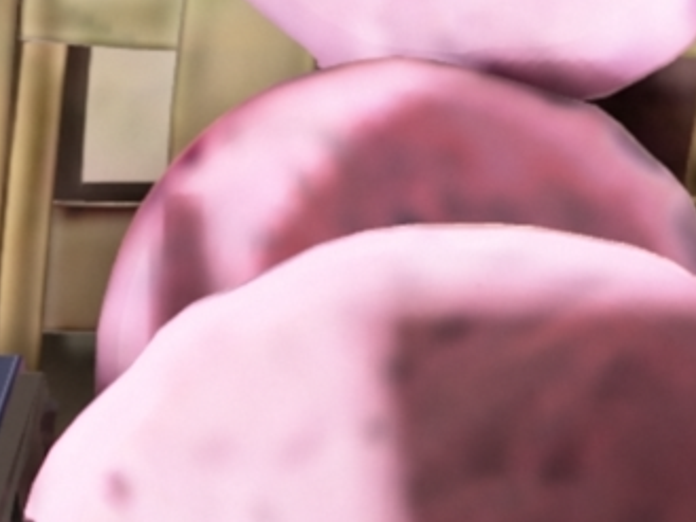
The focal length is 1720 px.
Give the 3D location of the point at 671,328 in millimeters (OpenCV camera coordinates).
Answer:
(25, 5, 129)

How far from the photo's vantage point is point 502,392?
0.434 feet

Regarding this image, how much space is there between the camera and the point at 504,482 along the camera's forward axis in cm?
13.9

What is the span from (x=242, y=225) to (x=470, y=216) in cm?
2.8

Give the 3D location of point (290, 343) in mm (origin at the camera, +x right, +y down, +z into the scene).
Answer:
(-4, 6, 129)

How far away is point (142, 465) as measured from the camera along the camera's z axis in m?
0.136

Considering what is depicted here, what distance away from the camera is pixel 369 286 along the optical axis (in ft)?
0.411

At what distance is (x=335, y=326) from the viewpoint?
127 millimetres

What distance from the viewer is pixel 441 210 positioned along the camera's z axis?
0.685ft

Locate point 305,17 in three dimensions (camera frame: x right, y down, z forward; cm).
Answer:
(-0.5, -3.0, 21.6)

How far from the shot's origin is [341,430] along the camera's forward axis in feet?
0.437

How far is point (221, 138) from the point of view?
214 mm

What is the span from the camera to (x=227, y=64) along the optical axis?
0.221 metres

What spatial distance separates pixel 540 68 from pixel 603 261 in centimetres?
9.0
